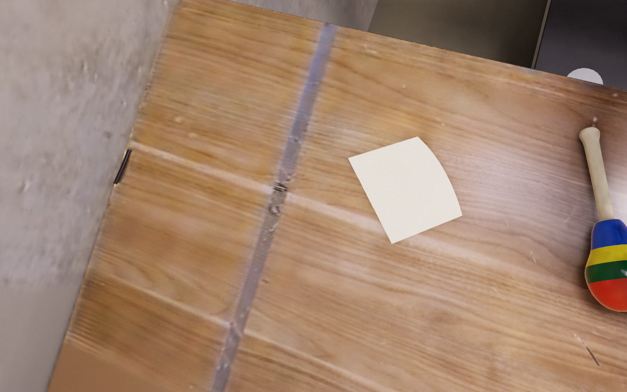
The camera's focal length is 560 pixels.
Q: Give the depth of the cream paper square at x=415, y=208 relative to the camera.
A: Seen from the camera, the cream paper square at x=415, y=208 lies at a depth of 63.7 cm.
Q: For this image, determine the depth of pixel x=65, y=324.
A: As far as I can tell, pixel x=65, y=324 is 76.1 cm from the camera.
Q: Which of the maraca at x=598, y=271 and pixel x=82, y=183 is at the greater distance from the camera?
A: Between the maraca at x=598, y=271 and pixel x=82, y=183, the greater distance from the camera belongs to pixel x=82, y=183.
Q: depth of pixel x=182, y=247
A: Seen from the camera, pixel x=182, y=247 lies at a depth of 71.1 cm.
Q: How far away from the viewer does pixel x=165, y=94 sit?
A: Relative to the camera, pixel x=165, y=94 sits at a depth of 74.0 cm.
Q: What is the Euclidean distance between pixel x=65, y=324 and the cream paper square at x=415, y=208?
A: Measured in 3D, the distance from pixel x=65, y=324 to the cream paper square at x=415, y=208 is 49.8 cm.
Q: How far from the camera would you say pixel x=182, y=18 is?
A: In camera coordinates, pixel x=182, y=18 has a depth of 74.5 cm.
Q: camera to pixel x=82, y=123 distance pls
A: The estimated depth of pixel x=82, y=123 from the camera is 66.9 cm.
